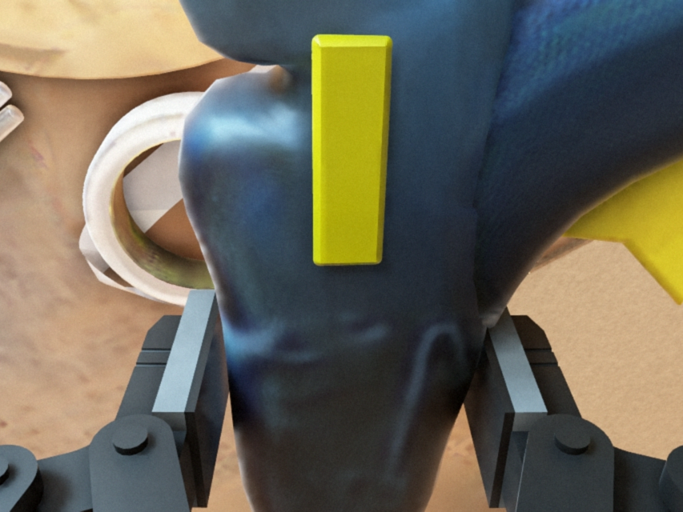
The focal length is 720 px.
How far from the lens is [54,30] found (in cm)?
29.0

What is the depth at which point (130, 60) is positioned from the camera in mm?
297

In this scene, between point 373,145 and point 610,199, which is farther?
point 610,199

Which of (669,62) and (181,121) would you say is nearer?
(669,62)

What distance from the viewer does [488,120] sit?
9.8 centimetres

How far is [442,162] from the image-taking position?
99mm

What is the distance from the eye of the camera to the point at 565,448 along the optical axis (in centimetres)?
10.3

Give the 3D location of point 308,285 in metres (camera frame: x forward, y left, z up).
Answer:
(0.108, 0.005, -0.004)

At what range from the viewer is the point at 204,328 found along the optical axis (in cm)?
13.0

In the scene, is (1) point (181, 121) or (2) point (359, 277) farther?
(1) point (181, 121)

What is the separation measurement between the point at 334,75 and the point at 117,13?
22.9cm

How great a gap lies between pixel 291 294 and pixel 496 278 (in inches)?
1.28

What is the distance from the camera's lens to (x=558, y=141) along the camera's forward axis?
0.330 ft

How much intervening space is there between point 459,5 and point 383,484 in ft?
0.284

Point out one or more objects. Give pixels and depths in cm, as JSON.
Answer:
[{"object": "small white tape roll", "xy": [171, 278], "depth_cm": 34.4}]

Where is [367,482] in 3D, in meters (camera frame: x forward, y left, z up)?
(0.134, -0.005, -0.042)

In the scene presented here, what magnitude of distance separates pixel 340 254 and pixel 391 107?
0.073 ft

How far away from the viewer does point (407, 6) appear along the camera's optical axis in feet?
0.288
